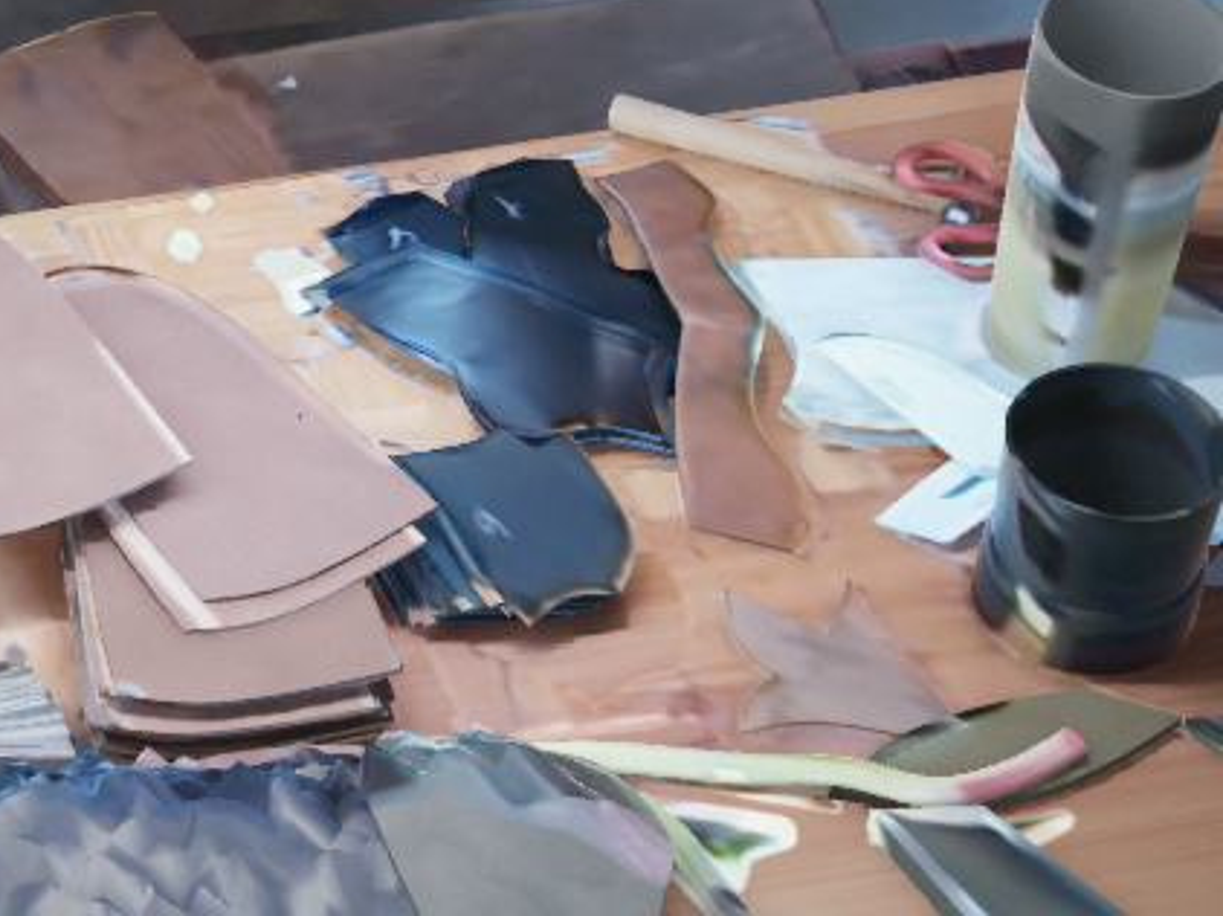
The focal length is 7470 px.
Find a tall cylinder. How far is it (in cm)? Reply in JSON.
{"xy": [1128, 117], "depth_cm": 442.2}
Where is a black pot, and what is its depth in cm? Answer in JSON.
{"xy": [1099, 462], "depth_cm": 447.2}
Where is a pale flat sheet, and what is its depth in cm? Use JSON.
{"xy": [795, 300], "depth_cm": 462.1}
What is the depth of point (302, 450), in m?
4.41
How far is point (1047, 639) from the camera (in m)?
4.40
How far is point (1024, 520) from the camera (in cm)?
436.7
